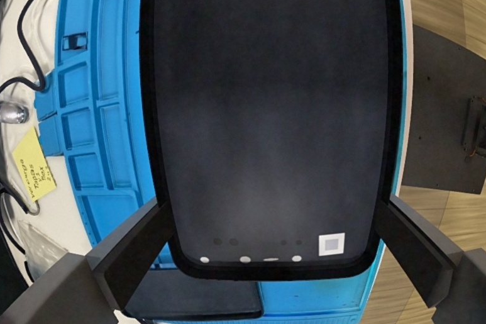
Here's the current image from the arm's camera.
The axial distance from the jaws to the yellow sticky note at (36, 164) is 9.7 centimeters.
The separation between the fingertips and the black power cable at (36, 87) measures 26.1 centimeters.
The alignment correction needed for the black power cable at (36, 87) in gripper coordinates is 23.2 centimeters left and 8.3 centimeters up.
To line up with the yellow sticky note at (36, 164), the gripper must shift left.
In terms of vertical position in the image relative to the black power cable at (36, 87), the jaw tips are further down.
